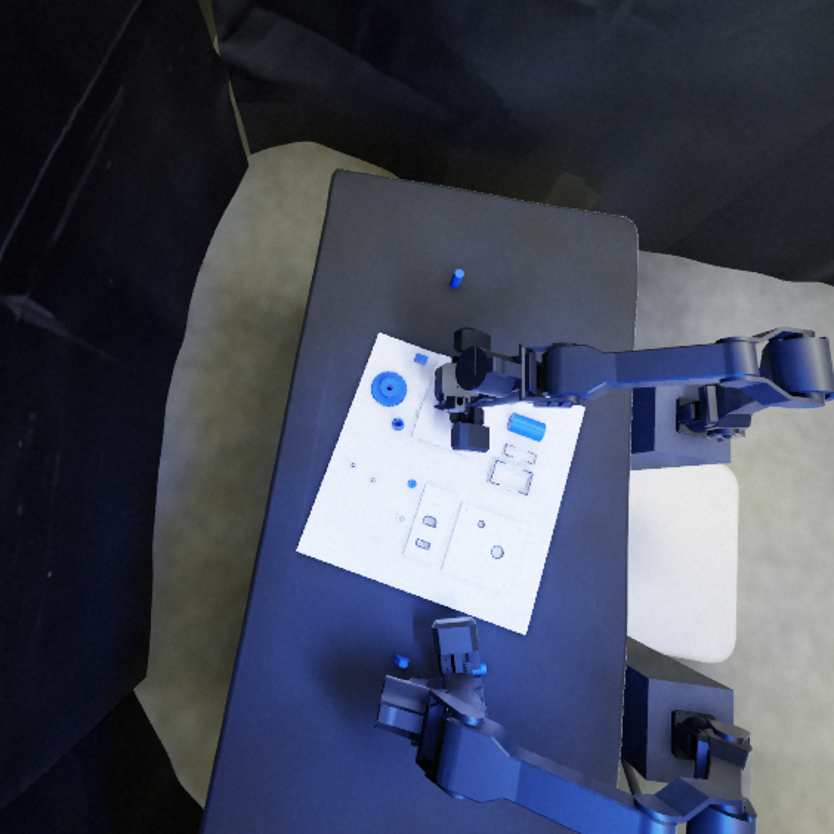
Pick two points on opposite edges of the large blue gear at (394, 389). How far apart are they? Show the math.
True span ≈ 6.3 cm
Edge pixels: (371, 389), (408, 389)
Span in the image = 408 - 371 = 37 px
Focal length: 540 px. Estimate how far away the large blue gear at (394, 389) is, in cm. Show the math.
Depth = focal length * true span / span in the image = 540 * 6.3 / 37 = 91.9 cm
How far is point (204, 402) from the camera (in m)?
1.625
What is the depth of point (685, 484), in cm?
145.5
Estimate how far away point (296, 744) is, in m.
0.784
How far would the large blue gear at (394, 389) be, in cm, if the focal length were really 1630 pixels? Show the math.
Depth = focal length * true span / span in the image = 1630 * 6.3 / 37 = 277.5 cm
